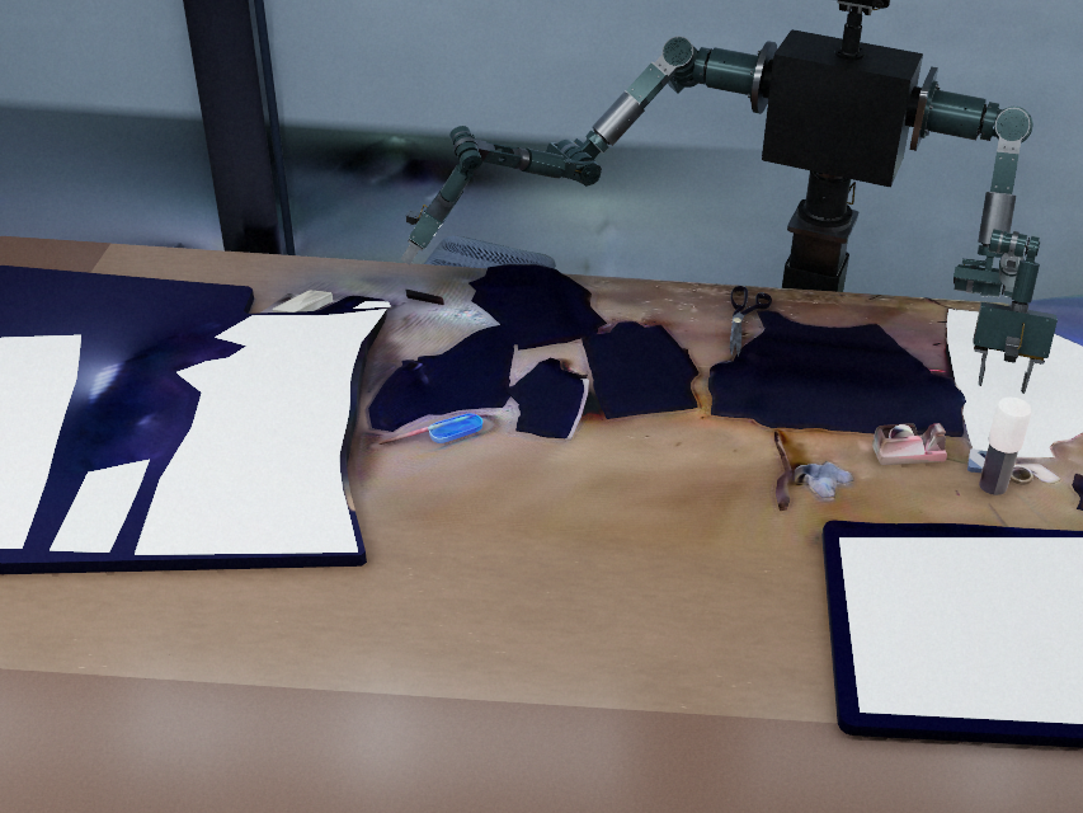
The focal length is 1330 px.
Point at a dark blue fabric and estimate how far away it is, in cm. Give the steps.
Pixel: (785, 367)
Endpoints: (719, 362), (963, 393)
Span in pixels = √((963 − 719)² + (393 − 362)²) = 246 px
Actual span ≈ 53.9 cm
Depth = focal length × actual span / span in pixels = 1330 × 53.9 / 246 = 291.4 cm
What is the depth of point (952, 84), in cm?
402.2
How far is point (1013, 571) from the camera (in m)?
2.444
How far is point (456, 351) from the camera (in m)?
2.940
